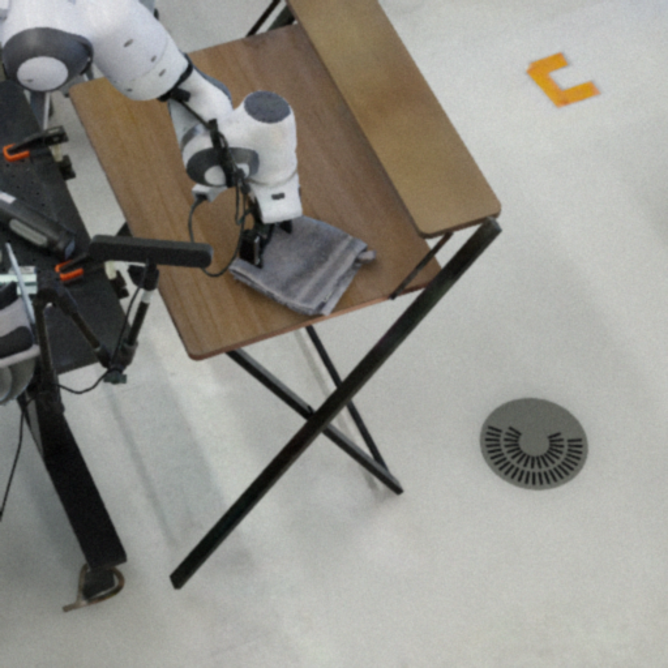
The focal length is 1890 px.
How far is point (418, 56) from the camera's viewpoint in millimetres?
4389

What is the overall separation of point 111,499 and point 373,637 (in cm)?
58.4

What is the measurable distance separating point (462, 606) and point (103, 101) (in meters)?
1.156

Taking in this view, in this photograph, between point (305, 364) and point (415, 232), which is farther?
point (305, 364)

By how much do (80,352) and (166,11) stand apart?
1.713 metres

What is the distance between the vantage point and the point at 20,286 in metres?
2.846

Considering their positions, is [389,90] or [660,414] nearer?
[389,90]

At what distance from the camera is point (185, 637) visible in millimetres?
3509

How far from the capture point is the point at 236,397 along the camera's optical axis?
3.822 meters

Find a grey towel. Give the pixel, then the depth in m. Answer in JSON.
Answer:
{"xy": [311, 251], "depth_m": 3.121}

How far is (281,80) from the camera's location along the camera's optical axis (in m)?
3.372

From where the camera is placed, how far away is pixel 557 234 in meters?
4.097

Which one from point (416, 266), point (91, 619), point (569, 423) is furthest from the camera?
point (569, 423)

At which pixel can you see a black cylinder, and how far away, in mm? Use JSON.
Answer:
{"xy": [30, 226], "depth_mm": 2998}

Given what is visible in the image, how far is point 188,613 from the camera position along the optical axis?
3537 mm

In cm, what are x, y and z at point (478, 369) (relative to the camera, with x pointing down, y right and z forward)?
(7.4, 29.7, 388.2)

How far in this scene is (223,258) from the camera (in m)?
3.133

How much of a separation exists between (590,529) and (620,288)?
0.597 metres

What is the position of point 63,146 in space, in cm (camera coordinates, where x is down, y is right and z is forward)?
(-41.6, -60.2, 419.1)
